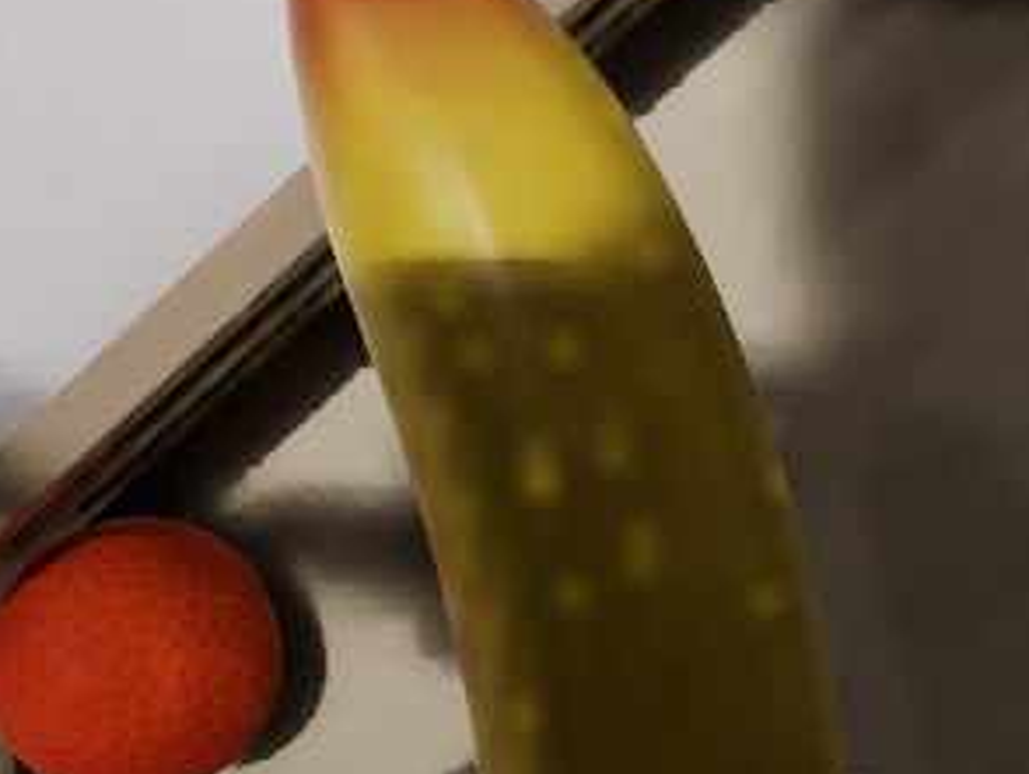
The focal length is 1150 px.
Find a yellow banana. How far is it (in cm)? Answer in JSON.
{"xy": [694, 628], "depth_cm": 9.3}
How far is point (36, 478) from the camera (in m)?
0.154
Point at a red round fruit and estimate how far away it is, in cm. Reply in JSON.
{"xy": [141, 635], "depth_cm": 16.6}
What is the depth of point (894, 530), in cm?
20.0
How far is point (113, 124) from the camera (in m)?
0.203
